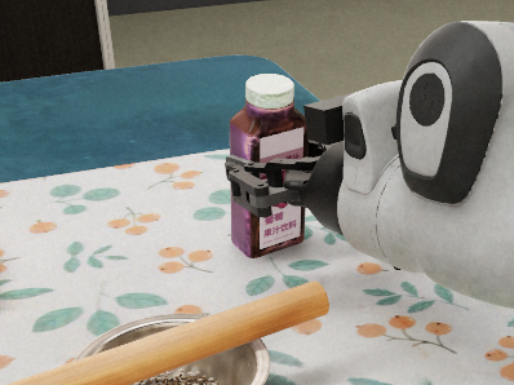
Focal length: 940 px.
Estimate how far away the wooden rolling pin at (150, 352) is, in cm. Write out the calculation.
Real span ≈ 2.5 cm
Opposite edges: (145, 337), (158, 374)
Span in pixels = √((158 − 145)² + (374 − 337)²) = 39 px
Distance = focal length × real span ÷ span in pixels = 940 × 2.5 ÷ 39 = 60.3 cm
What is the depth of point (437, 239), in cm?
60.0
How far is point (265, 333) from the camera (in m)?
0.654
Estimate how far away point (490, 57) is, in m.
0.556
